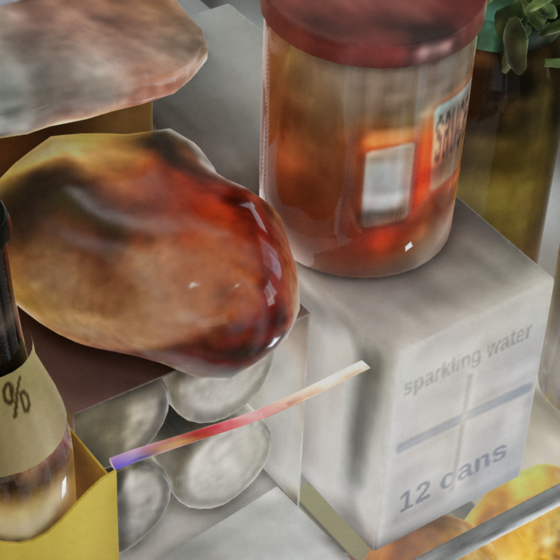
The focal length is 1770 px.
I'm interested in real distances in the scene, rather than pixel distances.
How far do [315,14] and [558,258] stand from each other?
18.9 cm

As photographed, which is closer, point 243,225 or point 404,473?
point 243,225

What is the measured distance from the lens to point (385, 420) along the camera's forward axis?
26.79 inches

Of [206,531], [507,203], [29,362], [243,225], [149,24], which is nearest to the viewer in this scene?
[29,362]

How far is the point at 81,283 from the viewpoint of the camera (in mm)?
620

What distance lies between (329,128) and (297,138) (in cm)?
1.6

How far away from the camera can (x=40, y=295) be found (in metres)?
0.63

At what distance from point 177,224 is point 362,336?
9.3cm

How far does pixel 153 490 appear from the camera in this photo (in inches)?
27.57

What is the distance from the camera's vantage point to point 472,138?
749 mm

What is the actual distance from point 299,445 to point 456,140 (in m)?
0.14

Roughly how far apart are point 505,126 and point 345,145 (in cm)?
11.9

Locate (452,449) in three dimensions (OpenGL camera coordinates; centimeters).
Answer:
(7.0, -6.9, -71.9)

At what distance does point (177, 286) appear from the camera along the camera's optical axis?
2.013ft

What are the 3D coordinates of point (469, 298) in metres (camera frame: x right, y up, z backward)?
(0.073, -0.007, -0.682)

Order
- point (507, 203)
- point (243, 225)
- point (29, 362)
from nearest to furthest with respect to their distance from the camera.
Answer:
point (29, 362) < point (243, 225) < point (507, 203)

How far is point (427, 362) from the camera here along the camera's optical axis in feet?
2.20

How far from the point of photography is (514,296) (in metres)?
0.68

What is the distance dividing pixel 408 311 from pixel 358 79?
0.10 m

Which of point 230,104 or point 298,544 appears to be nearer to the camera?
point 298,544

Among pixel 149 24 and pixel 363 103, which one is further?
pixel 149 24

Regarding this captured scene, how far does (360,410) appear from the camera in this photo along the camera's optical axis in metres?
0.69

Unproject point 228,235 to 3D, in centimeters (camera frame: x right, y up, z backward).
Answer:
(-1.8, 1.6, -62.4)
